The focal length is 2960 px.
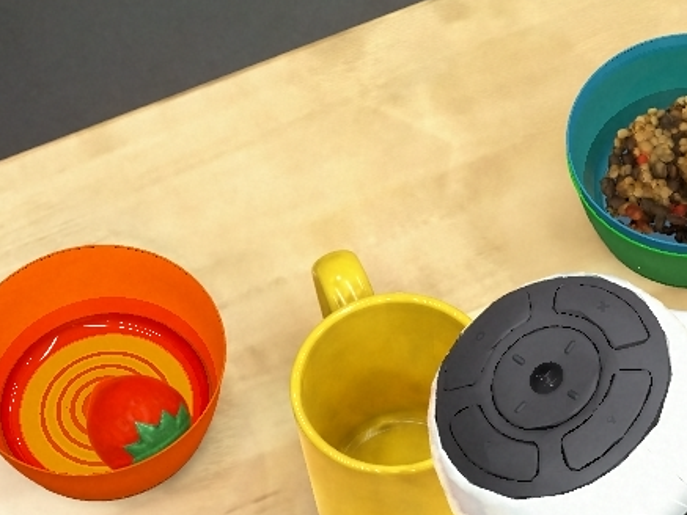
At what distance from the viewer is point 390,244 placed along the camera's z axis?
54.69 inches

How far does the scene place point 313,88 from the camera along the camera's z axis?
4.727 feet

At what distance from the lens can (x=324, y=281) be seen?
4.161 feet

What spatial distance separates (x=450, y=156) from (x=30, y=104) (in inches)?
50.86

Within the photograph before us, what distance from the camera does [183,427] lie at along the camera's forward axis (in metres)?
1.305

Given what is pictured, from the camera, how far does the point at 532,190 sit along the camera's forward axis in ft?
4.591

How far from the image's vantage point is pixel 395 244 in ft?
4.557

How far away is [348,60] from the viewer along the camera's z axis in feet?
4.752

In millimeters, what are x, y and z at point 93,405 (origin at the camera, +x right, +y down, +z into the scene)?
(-110, 65, 1309)

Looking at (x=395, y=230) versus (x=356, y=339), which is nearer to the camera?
(x=356, y=339)

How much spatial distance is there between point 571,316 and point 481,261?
57.5 centimetres

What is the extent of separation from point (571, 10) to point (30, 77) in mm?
1283

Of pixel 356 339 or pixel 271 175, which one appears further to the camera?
pixel 271 175

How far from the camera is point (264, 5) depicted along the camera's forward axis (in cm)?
270.6

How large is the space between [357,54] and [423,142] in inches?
2.46

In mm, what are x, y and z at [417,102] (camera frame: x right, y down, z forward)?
(36, -75, 1432)
